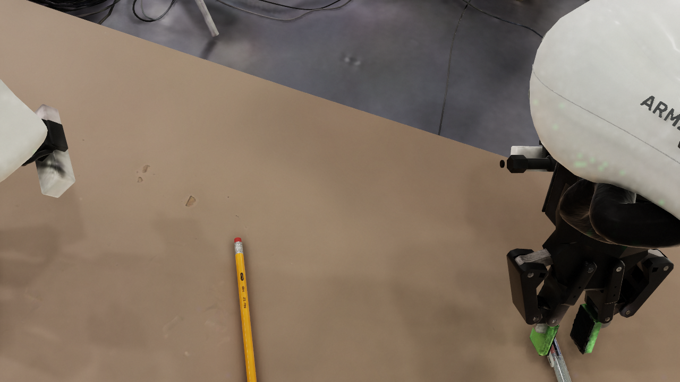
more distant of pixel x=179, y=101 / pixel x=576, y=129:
pixel x=179, y=101
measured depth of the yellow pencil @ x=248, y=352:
0.506 m
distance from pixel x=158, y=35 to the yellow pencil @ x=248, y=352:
1.702 m
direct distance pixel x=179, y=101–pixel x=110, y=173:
0.116 m
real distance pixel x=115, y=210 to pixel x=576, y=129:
0.430 m
